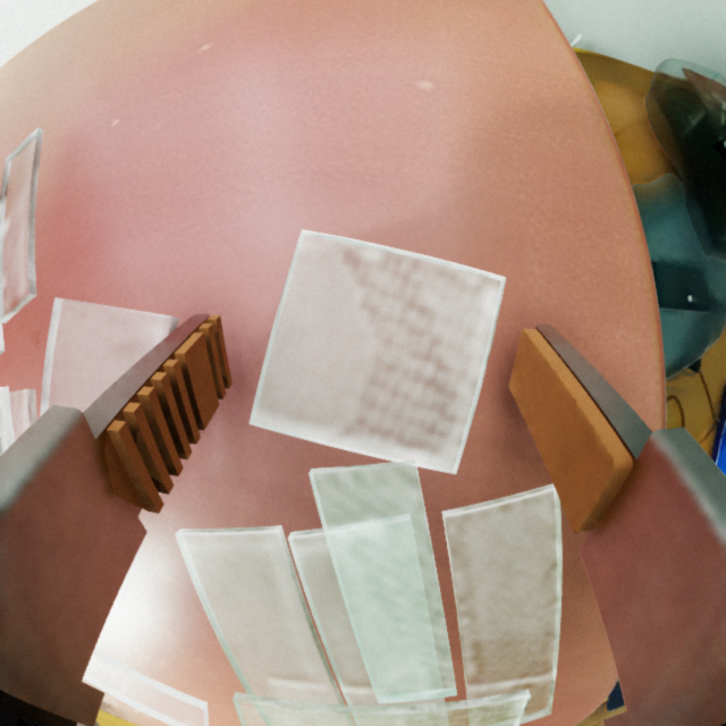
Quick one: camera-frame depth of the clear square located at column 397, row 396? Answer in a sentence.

The z-distance from the camera to the clear square located at column 397, row 396 is 3.2 inches.

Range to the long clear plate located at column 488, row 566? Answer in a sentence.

The long clear plate located at column 488, row 566 sits 3.2 inches from the camera.

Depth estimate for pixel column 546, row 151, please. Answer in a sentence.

Pixel column 546, row 151 lies at roughly 3.4 inches from the camera.

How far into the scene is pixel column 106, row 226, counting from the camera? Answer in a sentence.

The distance between the lens and pixel column 106, row 226 is 3.5 inches.

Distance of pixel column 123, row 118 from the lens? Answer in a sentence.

From the look of it, pixel column 123, row 118 is 3.6 inches from the camera.

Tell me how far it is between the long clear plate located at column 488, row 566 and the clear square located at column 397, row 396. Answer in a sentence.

The distance from the long clear plate located at column 488, row 566 to the clear square located at column 397, row 396 is 2.0 inches.

